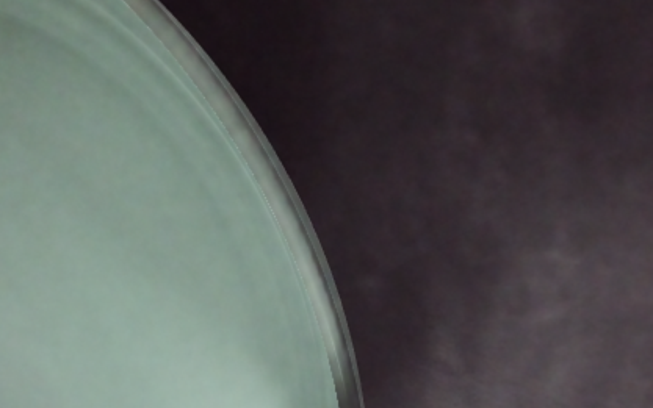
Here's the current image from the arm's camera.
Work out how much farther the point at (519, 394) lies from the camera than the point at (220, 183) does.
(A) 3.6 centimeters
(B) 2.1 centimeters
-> A
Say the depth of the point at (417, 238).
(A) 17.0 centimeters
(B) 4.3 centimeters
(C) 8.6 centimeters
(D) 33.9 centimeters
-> A
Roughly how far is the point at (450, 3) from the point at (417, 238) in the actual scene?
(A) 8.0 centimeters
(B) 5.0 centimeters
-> B
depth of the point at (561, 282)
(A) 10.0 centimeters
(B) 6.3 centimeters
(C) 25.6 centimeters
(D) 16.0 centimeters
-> D
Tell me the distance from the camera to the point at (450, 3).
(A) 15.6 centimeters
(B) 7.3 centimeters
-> A
